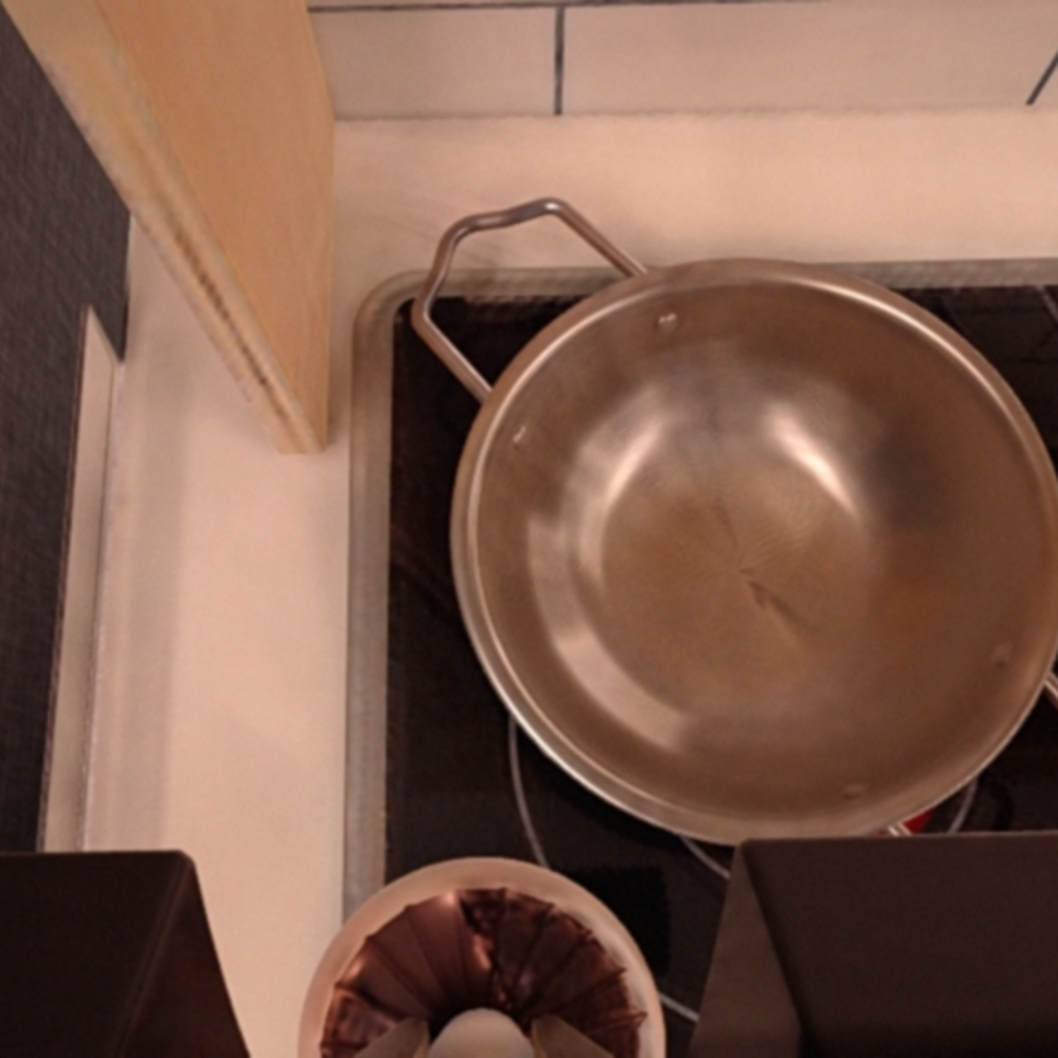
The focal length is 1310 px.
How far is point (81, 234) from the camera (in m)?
0.48
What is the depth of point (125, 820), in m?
0.24
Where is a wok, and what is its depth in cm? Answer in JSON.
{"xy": [842, 643], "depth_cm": 23.8}
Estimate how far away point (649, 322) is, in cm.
23.5
